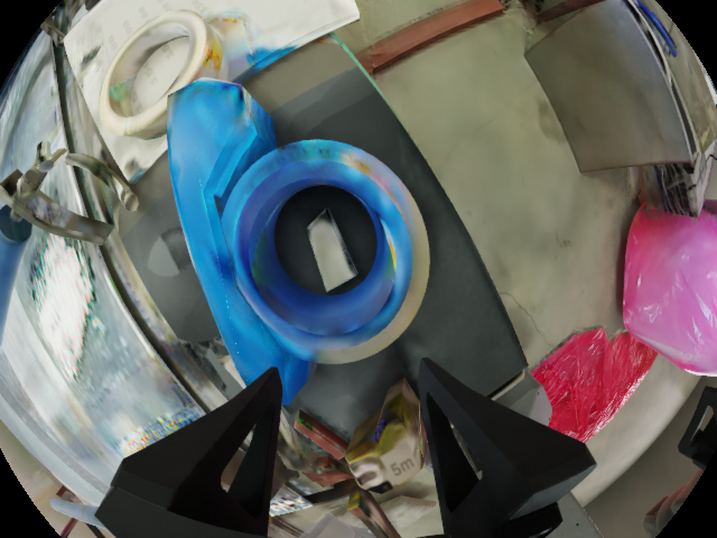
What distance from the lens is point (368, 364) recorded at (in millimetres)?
189

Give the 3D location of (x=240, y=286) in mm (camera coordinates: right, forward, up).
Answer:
(-57, 124, -8)

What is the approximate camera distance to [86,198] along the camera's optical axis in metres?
0.156

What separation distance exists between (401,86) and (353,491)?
3.560 ft

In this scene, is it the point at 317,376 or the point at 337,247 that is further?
the point at 317,376

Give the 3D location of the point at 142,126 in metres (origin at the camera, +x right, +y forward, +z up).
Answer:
(-0.133, 0.117, 0.088)

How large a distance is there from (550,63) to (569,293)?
1.029 metres

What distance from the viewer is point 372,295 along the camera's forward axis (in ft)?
0.480

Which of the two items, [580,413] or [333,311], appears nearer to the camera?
[333,311]

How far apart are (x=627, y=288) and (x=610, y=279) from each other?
0.134 m

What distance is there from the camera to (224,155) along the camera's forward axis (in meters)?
0.109

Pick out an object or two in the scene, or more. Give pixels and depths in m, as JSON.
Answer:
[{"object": "reddish-pink block", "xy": [335, 447], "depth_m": 0.188}, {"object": "cream tape roll", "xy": [202, 40], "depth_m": 0.109}, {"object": "tape measure", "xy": [391, 428], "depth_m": 0.157}, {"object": "blue tape dispenser", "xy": [272, 309], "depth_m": 0.125}]

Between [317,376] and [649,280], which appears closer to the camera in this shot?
[317,376]

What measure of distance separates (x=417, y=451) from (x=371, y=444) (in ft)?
0.119

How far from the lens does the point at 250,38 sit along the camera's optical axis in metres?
0.132

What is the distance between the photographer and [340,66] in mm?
148

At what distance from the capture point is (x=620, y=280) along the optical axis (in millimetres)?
1034

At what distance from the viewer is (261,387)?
3.38 inches
